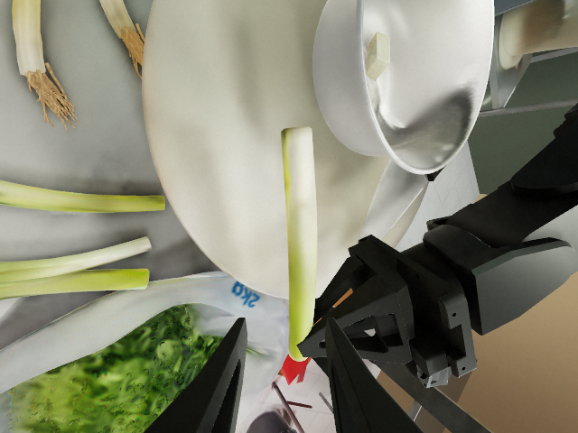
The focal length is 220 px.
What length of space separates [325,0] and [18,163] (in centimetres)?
28.9

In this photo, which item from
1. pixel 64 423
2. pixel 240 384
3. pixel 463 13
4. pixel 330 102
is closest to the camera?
pixel 240 384

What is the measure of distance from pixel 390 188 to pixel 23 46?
356 millimetres

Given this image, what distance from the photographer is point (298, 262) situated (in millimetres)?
144

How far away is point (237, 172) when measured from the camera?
17.7 centimetres

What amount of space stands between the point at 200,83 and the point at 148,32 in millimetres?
35

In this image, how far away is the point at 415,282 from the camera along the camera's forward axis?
0.16 meters

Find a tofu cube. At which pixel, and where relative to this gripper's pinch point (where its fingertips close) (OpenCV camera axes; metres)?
[374, 59], offset (0.082, -0.199, 0.111)

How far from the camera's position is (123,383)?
0.734ft

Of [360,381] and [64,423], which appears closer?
[360,381]

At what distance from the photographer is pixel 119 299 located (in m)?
0.22

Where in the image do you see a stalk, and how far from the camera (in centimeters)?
[297, 168], 12.4 centimeters

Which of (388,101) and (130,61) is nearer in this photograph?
(130,61)

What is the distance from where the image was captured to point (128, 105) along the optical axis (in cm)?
21.6

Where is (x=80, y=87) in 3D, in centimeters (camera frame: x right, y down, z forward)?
(-18.2, -11.3, 19.6)

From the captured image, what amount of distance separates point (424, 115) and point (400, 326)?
0.21 m

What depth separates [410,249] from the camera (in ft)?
0.60

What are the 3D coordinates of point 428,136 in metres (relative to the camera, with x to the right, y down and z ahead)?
(0.136, -0.078, 0.218)

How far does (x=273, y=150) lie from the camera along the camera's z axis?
19.0 cm

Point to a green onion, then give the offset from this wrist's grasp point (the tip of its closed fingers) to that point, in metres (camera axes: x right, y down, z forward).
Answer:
[118, 23], offset (-0.143, -0.213, 0.088)
